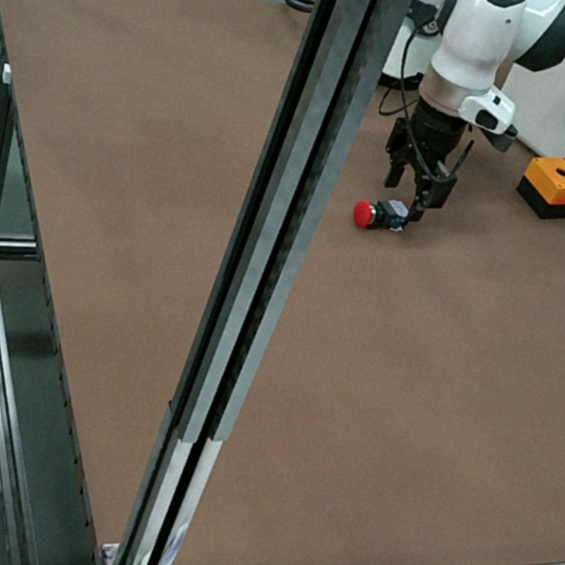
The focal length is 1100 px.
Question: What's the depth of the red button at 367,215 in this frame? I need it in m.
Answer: 1.57

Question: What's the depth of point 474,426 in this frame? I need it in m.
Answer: 1.36

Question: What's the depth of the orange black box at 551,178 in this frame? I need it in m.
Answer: 1.73

